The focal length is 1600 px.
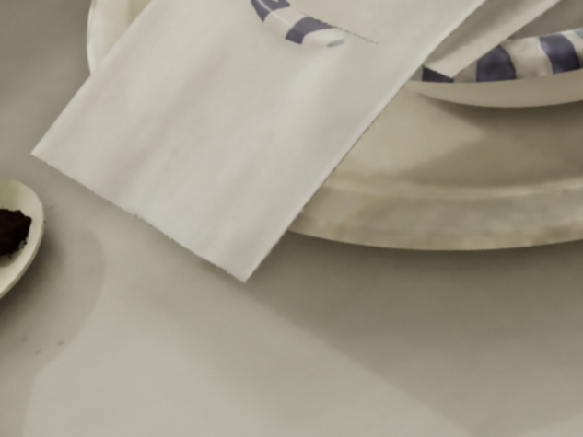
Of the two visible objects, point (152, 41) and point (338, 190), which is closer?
point (338, 190)

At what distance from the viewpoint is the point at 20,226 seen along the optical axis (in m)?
0.376

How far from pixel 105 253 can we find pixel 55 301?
1.7 cm

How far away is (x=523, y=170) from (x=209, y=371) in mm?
84

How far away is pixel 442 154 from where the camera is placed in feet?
1.208

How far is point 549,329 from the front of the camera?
32.6cm

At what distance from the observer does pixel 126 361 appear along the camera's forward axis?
0.347m

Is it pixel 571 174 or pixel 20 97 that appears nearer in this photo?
pixel 571 174

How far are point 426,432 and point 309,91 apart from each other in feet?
0.253

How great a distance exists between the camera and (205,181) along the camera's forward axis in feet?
1.120

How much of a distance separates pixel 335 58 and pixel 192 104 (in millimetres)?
36

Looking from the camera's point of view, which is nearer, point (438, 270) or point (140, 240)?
point (438, 270)

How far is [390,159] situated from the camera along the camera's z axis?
0.371 metres

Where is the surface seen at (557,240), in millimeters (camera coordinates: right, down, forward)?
(53, 4, 319)

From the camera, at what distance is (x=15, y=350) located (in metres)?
0.357

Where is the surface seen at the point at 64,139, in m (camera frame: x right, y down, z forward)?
(-0.052, -0.018, 0.369)

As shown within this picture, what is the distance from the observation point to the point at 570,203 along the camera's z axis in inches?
12.67
